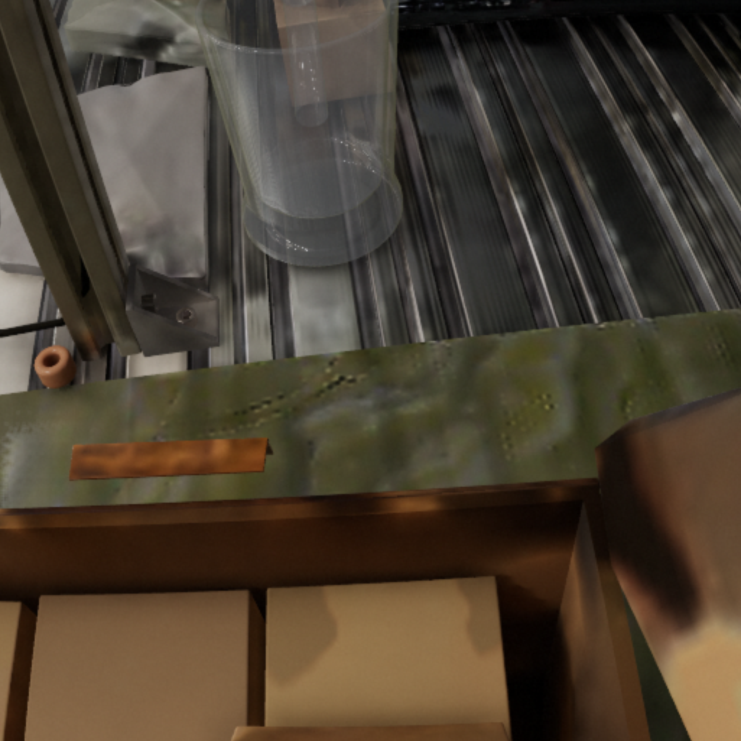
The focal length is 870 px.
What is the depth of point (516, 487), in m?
0.183
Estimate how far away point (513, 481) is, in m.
0.345
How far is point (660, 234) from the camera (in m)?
0.420
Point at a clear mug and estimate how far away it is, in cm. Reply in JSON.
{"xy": [291, 85], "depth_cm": 32.6}
